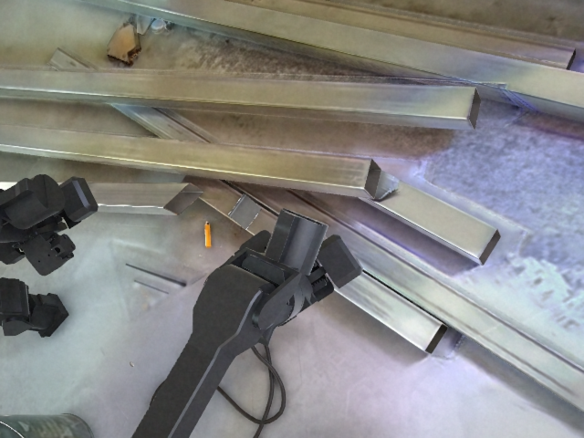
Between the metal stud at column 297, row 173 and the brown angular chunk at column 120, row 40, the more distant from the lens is the brown angular chunk.
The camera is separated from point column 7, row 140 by 49.7 in.
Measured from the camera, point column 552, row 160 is 33.6 in away.
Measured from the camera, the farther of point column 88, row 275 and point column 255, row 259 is point column 88, row 275.
